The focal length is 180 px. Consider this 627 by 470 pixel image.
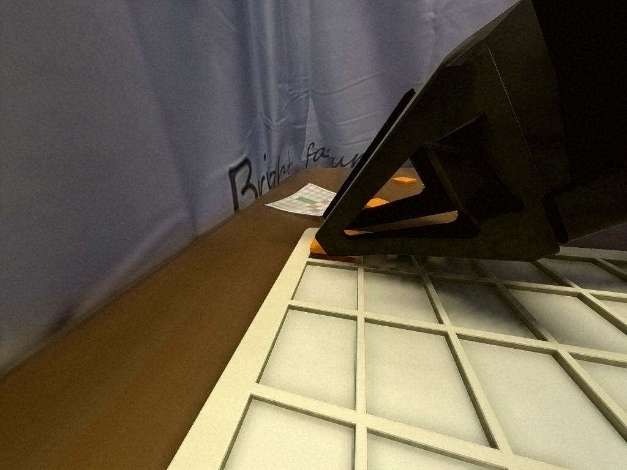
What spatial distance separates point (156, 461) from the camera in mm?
42

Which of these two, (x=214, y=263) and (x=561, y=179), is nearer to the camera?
(x=561, y=179)

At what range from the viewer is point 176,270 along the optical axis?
0.10 meters

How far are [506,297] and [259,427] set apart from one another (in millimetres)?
100

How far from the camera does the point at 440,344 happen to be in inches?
2.39

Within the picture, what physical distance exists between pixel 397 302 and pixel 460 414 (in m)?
0.04

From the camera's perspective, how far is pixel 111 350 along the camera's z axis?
0.06m

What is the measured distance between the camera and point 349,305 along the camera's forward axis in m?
0.08

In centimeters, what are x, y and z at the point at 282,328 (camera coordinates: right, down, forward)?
(-1.1, 3.5, 6.8)

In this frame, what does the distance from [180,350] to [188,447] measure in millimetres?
31

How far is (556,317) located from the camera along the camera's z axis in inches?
2.69

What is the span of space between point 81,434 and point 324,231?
3.70 inches

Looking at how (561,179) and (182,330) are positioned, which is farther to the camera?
(182,330)

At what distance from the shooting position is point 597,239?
119 mm

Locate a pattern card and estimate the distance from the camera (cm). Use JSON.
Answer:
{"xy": [314, 195], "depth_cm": 21.7}

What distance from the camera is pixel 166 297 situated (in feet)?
0.28

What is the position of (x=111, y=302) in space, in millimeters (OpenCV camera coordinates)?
(-94, 31, 84)

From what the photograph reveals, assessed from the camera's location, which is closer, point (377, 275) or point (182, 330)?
point (182, 330)
